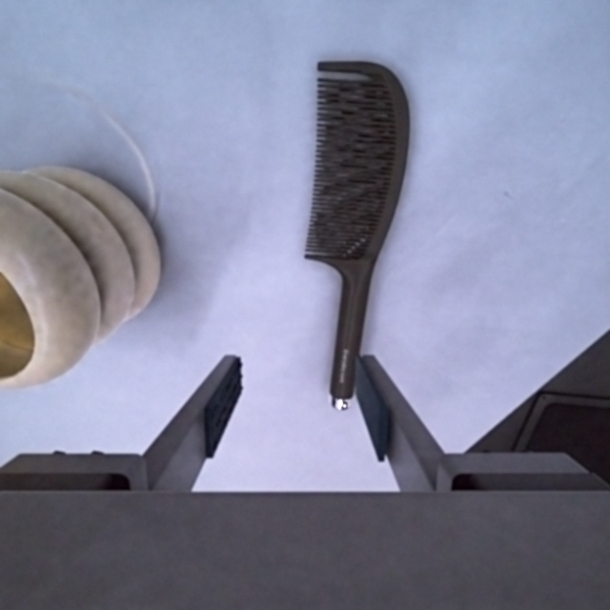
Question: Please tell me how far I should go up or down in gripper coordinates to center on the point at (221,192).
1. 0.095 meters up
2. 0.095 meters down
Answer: 1.

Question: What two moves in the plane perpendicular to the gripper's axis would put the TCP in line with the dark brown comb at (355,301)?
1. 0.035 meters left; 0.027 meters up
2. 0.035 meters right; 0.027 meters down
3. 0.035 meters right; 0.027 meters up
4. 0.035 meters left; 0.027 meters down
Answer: 3.

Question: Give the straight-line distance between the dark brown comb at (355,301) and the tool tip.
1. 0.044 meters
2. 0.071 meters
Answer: 2.

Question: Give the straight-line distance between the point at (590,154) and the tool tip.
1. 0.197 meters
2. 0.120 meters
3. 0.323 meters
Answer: 1.

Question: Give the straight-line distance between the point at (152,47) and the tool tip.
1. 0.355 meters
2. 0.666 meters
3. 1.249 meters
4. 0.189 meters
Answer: 4.

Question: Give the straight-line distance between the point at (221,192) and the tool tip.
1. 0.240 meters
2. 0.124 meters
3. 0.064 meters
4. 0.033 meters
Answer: 2.

